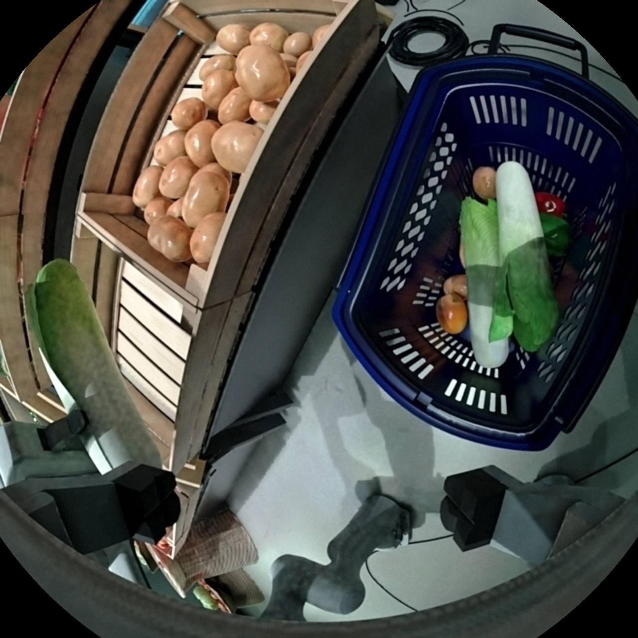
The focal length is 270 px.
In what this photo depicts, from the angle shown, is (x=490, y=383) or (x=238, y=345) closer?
(x=490, y=383)

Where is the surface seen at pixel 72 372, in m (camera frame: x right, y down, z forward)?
(-0.232, 0.050, 0.171)

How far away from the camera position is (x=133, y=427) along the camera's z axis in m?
0.183

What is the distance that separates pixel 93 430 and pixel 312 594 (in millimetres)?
550

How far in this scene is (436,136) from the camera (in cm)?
27.8

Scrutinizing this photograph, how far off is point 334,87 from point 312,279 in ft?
1.352

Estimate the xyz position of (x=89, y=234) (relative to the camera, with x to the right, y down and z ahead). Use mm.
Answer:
(-430, -160, 351)

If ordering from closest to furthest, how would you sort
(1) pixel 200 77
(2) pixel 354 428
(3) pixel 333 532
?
(1) pixel 200 77
(2) pixel 354 428
(3) pixel 333 532

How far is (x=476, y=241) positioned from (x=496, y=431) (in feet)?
0.983

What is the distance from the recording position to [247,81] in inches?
8.62

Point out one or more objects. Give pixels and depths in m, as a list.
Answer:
- blue basket (361,292): 0.324 m
- brown potato (268,73): 0.209 m
- cabbage (523,258): 0.288 m

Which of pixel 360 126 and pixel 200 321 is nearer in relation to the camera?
pixel 200 321

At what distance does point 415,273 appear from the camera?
15.97 inches

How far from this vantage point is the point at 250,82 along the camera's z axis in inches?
8.63

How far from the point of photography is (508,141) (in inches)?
11.79

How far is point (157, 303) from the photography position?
471mm

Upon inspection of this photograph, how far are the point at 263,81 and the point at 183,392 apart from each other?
1.350 ft

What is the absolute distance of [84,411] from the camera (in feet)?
0.528
